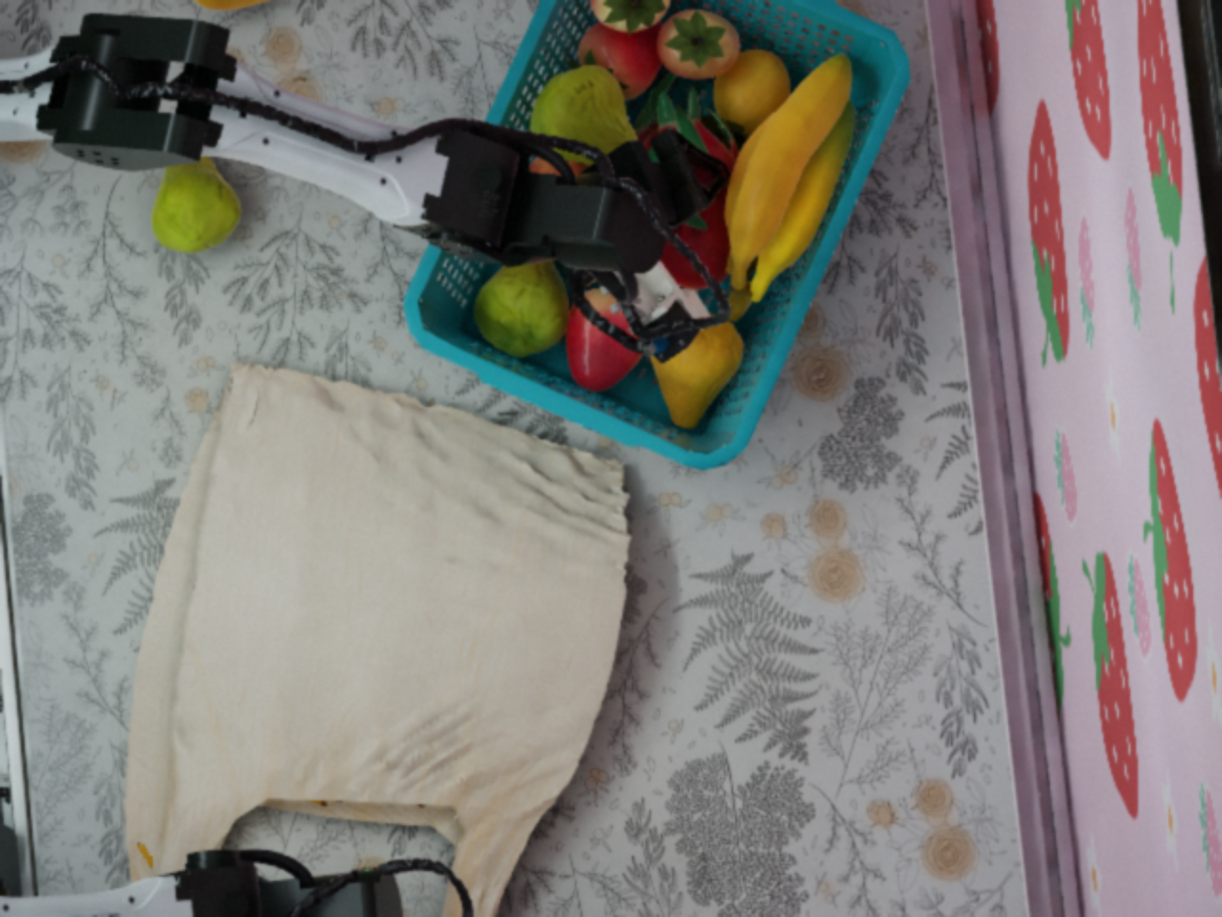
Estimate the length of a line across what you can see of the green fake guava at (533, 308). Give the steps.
Real size ≈ 6.9 cm
Edge pixels: (473, 315), (568, 305)
Size in pixels = √((568 - 473)² + (315 - 305)²) = 96 px
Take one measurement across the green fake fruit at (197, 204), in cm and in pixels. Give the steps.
Real size ≈ 6.3 cm
Edge pixels: (150, 218), (235, 194)
Size in pixels = √((235 - 150)² + (218 - 194)²) = 88 px
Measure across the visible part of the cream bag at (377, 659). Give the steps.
Real size ≈ 33.5 cm
Edge pixels: (149, 612), (601, 706)
Size in pixels = √((601 - 149)² + (706 - 612)²) = 462 px
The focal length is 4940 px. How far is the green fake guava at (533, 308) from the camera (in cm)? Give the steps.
Distance from the camera = focal length · real size / size in pixels = 4940 · 6.9 / 96 = 355.1 cm
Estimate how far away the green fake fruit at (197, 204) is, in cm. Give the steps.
Distance from the camera = focal length · real size / size in pixels = 4940 · 6.3 / 88 = 353.7 cm
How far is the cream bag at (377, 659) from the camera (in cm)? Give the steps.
Distance from the camera = focal length · real size / size in pixels = 4940 · 33.5 / 462 = 358.2 cm
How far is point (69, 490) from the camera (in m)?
3.566
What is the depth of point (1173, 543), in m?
2.925
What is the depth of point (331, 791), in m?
3.500
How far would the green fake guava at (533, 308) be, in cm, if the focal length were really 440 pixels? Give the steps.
Distance from the camera = focal length · real size / size in pixels = 440 · 6.9 / 96 = 31.6 cm
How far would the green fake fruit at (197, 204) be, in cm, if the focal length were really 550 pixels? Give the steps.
Distance from the camera = focal length · real size / size in pixels = 550 · 6.3 / 88 = 39.4 cm
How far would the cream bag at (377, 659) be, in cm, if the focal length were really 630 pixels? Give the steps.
Distance from the camera = focal length · real size / size in pixels = 630 · 33.5 / 462 = 45.7 cm
